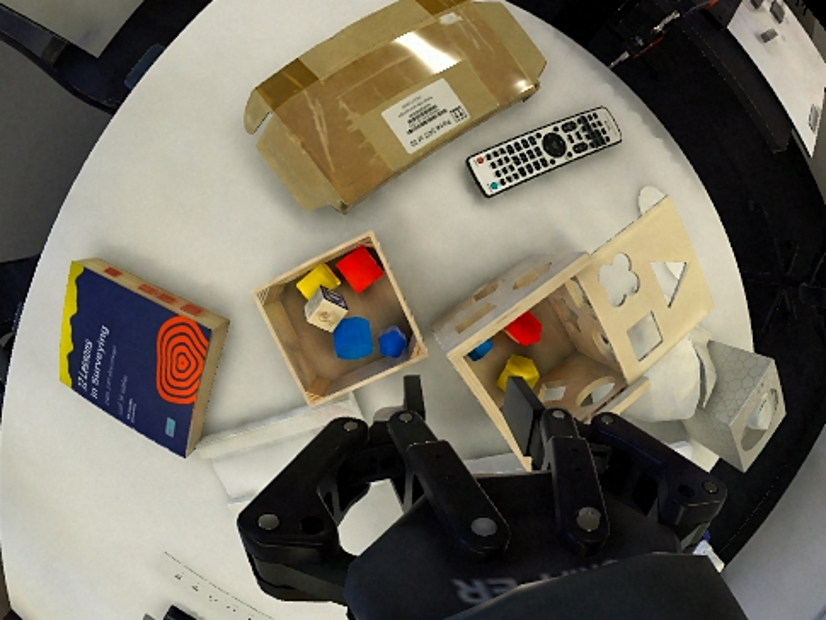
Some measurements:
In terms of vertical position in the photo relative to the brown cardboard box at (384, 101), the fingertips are further down.
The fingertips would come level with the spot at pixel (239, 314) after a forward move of 24.0cm.
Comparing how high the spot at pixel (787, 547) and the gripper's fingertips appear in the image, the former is lower.
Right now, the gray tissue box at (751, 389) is 41.6cm from the gripper tips.
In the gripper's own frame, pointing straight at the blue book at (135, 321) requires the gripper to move down.
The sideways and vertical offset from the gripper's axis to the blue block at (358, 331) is 6.6cm to the left and 2.8cm down.
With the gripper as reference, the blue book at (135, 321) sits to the left.
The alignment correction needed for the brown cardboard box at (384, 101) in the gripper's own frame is 4.2cm to the left and 19.7cm up.
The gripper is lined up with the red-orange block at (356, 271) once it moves 7.1cm to the left and 2.4cm up.
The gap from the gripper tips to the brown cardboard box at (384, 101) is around 28.9cm.
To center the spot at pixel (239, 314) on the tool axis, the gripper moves 21.3cm to the left and 2.4cm down.
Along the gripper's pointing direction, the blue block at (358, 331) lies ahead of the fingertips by 18.3cm.
